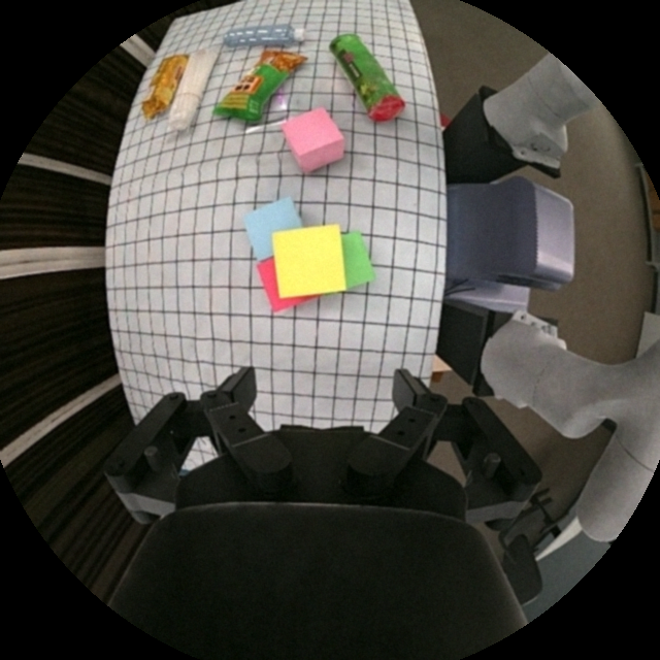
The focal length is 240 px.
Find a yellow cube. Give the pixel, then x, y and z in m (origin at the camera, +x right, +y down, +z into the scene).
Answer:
[299,262], at (-0.031, -0.070, 0.244)

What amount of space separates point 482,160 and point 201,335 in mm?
710

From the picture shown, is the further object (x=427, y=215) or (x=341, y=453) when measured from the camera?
(x=427, y=215)

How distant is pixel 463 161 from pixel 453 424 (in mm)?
610

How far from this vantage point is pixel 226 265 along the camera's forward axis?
0.38 m

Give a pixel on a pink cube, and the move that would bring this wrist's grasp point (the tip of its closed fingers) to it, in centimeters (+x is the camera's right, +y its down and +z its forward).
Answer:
(306, 140), offset (-2.9, -29.4, 11.6)

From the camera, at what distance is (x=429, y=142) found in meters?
0.32

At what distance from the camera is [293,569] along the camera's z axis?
0.60 inches

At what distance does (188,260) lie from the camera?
0.38 m

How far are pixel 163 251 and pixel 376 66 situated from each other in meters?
0.51

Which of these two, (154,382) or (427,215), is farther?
(154,382)

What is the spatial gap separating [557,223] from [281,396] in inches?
26.22

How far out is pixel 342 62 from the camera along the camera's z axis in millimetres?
241

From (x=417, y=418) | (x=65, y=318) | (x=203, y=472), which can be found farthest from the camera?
(x=65, y=318)

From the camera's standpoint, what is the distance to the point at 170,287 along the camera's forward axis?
0.39 m

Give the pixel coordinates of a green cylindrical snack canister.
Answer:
(345, 54)

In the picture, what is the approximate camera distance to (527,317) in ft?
1.20

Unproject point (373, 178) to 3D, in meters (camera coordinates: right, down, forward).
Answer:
(0.071, -0.245, 0.341)

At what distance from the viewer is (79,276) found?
15.83 inches

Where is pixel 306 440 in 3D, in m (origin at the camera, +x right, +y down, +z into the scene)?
(-0.008, 0.037, 0.075)
